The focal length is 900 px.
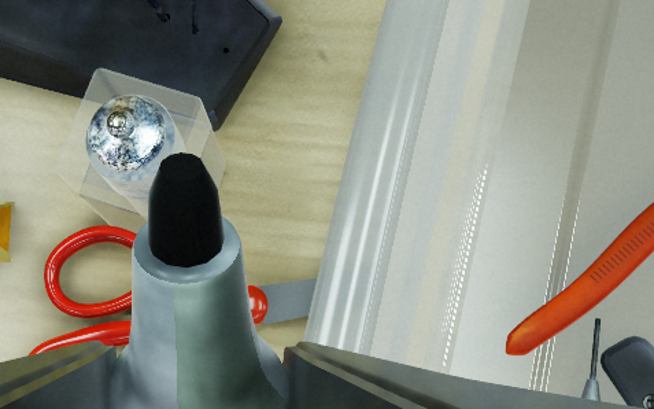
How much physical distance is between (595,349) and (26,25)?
250mm

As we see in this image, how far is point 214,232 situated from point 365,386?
0.76 inches

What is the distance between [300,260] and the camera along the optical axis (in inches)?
14.14

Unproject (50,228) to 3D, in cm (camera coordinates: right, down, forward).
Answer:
(-11.4, 1.0, 36.3)

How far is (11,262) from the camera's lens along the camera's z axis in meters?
0.359

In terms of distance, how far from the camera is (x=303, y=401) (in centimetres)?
7.2

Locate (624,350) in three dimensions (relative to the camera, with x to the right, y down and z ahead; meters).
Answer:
(0.103, 0.051, 0.342)

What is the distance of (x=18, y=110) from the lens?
0.376m

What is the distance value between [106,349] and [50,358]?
0.056ft

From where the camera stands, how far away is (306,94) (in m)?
0.376

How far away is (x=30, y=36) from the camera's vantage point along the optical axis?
0.354m

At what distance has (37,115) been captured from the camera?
37.5 cm

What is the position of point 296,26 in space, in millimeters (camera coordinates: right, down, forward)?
(-13, -76, 384)

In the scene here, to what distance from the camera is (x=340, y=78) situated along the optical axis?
37.8cm

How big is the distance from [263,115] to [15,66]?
108 millimetres

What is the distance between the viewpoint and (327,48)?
1.250 ft
